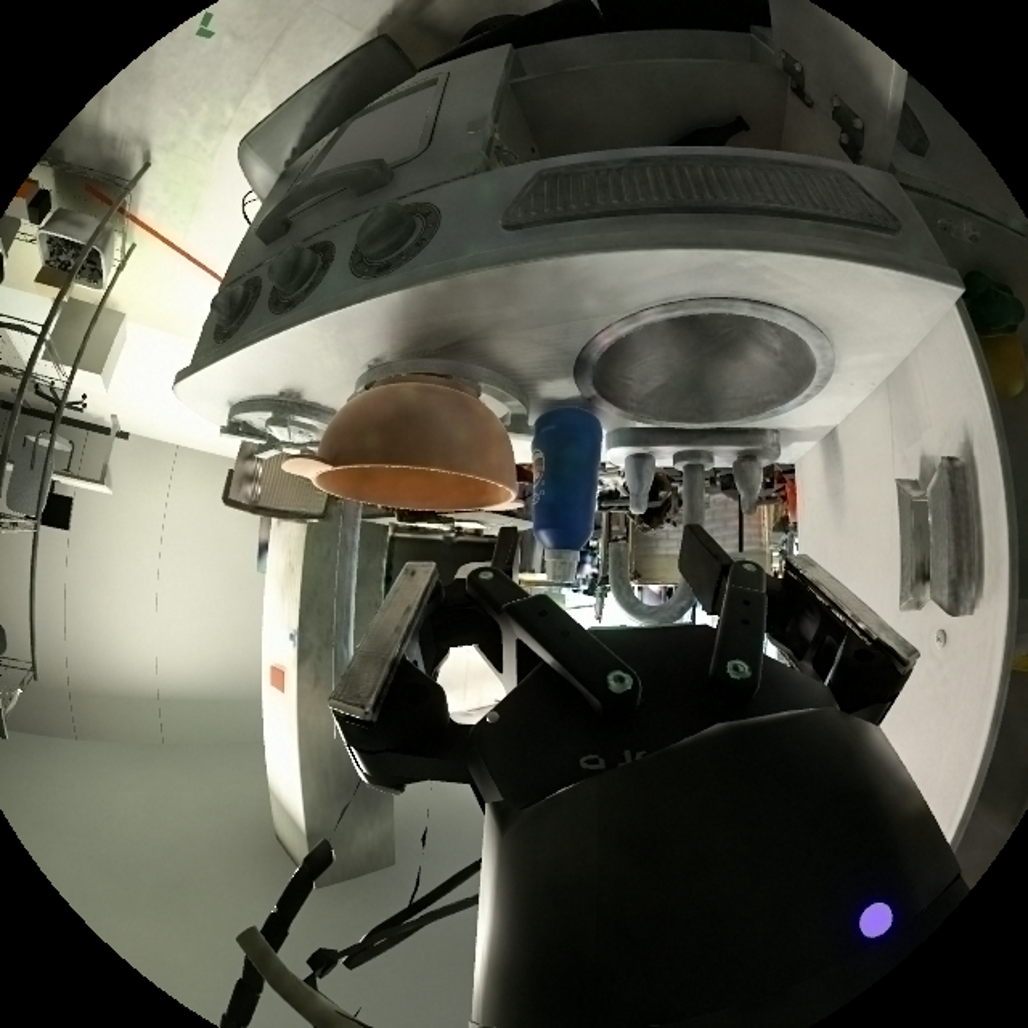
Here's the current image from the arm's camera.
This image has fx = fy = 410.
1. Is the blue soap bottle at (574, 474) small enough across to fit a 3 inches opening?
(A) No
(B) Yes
B
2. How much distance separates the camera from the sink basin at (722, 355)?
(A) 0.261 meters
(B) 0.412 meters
A
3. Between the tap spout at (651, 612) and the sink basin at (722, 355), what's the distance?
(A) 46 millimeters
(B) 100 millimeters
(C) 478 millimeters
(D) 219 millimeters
D
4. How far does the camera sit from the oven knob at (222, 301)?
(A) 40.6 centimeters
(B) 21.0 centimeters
B
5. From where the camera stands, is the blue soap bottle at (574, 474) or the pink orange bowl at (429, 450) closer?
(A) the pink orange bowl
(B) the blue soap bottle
A
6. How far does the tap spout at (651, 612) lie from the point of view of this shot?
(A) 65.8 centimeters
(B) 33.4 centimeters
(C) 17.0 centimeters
B
